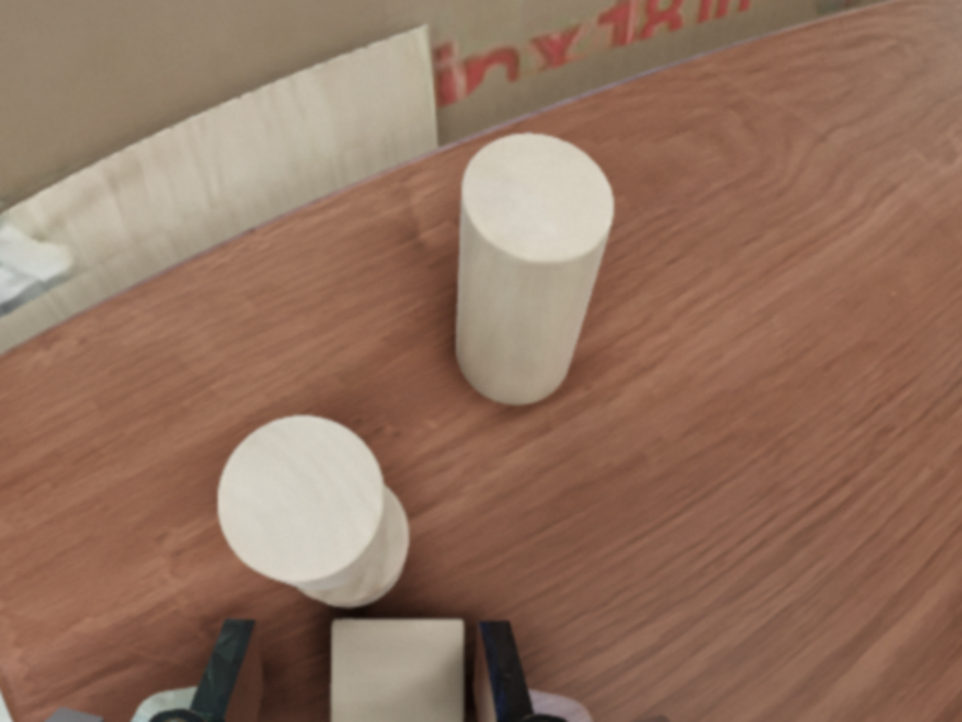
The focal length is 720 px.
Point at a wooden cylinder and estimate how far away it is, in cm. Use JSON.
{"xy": [512, 250], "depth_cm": 13.4}
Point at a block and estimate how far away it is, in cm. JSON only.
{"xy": [391, 672], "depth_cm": 15.0}
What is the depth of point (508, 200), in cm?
13.8
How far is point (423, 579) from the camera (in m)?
0.172
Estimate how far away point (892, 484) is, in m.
0.178
